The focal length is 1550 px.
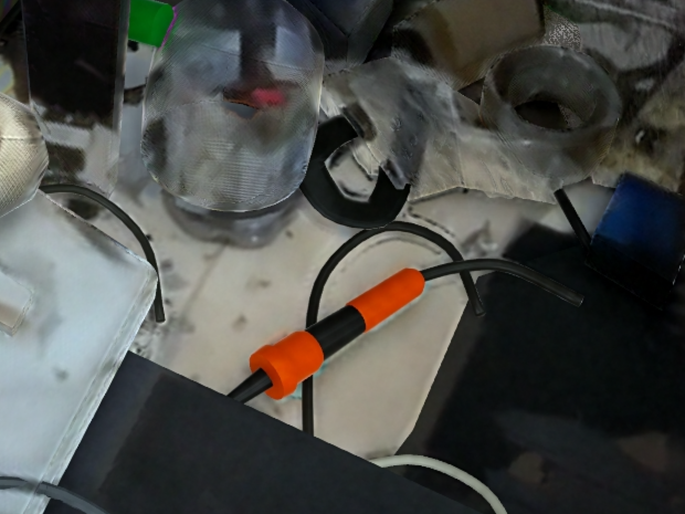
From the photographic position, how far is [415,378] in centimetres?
95.7

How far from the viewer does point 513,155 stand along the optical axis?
3.393 feet

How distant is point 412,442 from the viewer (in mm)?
928

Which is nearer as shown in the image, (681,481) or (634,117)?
(681,481)

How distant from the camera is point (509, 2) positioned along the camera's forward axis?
1120 mm

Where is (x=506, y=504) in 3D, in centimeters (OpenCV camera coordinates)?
(9.6, 14.5, 90.7)

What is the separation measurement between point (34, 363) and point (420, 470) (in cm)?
50.1

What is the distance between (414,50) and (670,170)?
0.641 feet

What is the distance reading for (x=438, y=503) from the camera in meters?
0.461

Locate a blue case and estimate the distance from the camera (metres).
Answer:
[641,255], 0.978 metres

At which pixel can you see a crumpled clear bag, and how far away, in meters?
(443,136), 1.028 meters

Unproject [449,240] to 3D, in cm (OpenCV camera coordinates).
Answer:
(7.0, -1.1, 102.0)

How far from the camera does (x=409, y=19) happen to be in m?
1.087

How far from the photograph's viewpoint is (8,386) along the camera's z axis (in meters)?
0.440

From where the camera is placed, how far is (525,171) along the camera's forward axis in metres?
1.035

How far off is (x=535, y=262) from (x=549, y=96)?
0.469 ft

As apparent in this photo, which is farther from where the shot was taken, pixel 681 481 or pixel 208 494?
pixel 681 481

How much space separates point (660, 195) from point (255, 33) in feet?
0.935

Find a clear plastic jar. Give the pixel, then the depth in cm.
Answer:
[232, 53], 94.1 cm

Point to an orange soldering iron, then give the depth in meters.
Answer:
(315, 344), 0.925 meters
